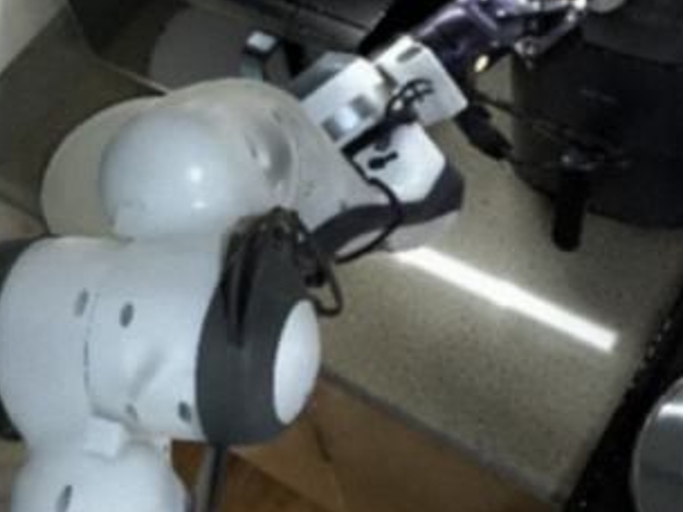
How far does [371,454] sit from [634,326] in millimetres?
457

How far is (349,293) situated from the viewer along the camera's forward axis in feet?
4.458

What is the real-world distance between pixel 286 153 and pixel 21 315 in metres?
0.196

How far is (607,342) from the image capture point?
1.284 metres

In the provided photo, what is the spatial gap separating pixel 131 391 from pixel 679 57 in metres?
0.702

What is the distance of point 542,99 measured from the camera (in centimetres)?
124.3

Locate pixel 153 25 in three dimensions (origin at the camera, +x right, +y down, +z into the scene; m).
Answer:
(-0.227, -0.278, 1.377)

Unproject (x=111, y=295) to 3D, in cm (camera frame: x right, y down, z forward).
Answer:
(-12.4, 2.1, 62.0)

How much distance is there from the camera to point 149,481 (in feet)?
2.047

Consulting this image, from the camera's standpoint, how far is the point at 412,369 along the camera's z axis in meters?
1.298

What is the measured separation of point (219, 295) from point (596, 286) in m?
0.792

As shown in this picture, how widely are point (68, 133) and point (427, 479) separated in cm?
65.7

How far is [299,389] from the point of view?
0.627 m

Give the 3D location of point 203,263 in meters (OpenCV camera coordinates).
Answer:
(-0.075, 0.004, 0.629)

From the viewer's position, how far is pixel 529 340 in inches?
51.09

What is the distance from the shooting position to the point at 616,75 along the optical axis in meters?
1.147

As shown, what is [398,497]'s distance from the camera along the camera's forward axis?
1.691 metres
